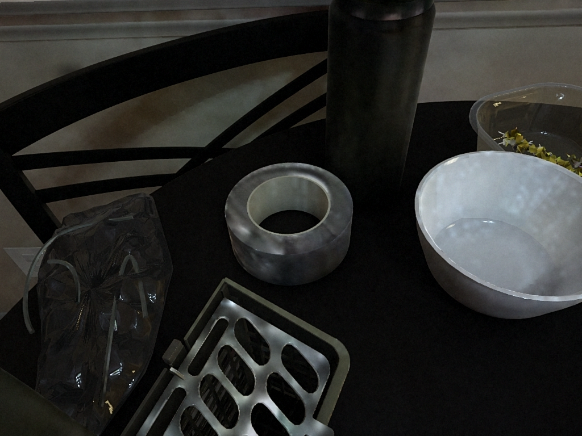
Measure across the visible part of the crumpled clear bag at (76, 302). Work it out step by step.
Physical size ≈ 12.4 cm
Opposite edges: (23, 290), (159, 323)
Apparent size = √((159 − 23)² + (323 − 290)²) = 140 px
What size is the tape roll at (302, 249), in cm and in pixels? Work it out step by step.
Physical size ≈ 11.3 cm
Opposite edges: (226, 223), (351, 223)
Apparent size = 351 − 226 = 125 px
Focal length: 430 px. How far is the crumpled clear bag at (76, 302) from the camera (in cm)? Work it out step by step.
Depth = focal length × physical size ÷ apparent size = 430 × 12.4 ÷ 140 = 38.1 cm
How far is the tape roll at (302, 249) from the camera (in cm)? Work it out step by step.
Depth = focal length × physical size ÷ apparent size = 430 × 11.3 ÷ 125 = 38.9 cm
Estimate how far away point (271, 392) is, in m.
0.344
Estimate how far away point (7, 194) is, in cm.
45.2
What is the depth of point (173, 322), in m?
0.389
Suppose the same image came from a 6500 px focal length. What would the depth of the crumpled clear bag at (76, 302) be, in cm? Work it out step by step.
Depth = focal length × physical size ÷ apparent size = 6500 × 12.4 ÷ 140 = 575.7 cm
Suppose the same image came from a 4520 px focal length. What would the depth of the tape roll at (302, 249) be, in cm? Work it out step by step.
Depth = focal length × physical size ÷ apparent size = 4520 × 11.3 ÷ 125 = 408.6 cm
